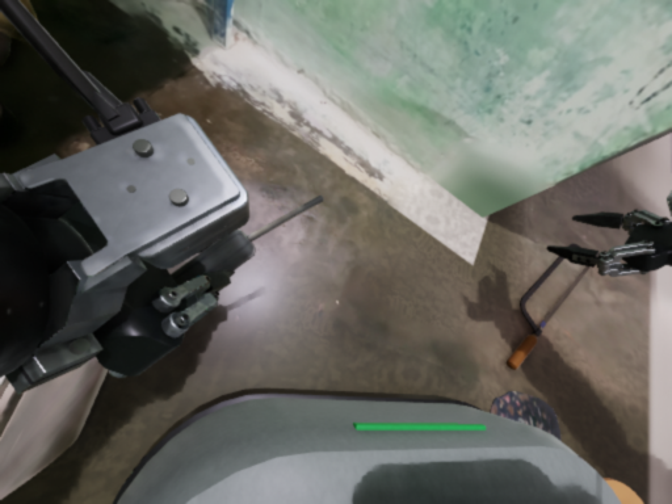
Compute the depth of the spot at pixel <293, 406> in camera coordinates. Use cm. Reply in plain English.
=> 32.2 cm or so.
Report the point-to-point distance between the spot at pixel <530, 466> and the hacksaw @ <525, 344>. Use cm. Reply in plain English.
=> I get 42.1 cm.
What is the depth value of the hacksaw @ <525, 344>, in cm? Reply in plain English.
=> That's 63.5 cm.
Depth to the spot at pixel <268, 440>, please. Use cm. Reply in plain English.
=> Close to 23.3 cm.
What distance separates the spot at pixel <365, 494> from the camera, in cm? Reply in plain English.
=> It's 21.8 cm away.
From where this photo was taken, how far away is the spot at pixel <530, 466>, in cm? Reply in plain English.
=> It's 28.3 cm away.
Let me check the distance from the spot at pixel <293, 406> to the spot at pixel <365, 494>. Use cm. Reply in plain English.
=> 12.6 cm or so.
